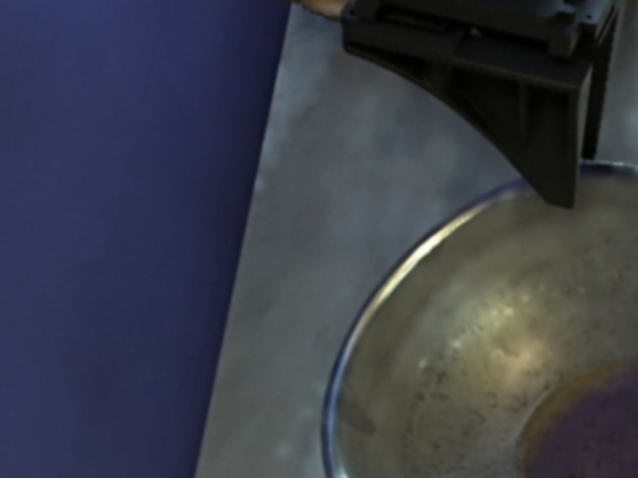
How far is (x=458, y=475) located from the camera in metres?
0.67

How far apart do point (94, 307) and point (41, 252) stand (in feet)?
0.14

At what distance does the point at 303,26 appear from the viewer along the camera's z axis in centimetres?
98.8

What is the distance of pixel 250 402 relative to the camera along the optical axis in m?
0.80

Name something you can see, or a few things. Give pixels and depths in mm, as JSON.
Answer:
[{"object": "silver metal bowl", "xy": [494, 401], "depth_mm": 687}]

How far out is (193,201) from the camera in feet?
2.93

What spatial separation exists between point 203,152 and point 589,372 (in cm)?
33.1

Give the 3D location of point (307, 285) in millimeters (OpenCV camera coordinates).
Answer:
(-5, 26, 828)

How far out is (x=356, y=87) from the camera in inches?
35.96

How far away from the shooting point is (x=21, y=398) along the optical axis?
0.72 metres

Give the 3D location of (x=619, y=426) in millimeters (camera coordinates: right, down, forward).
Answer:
(134, 84, 646)

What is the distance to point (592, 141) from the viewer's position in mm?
656

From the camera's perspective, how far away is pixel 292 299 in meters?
0.83

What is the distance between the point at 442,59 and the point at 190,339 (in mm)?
316
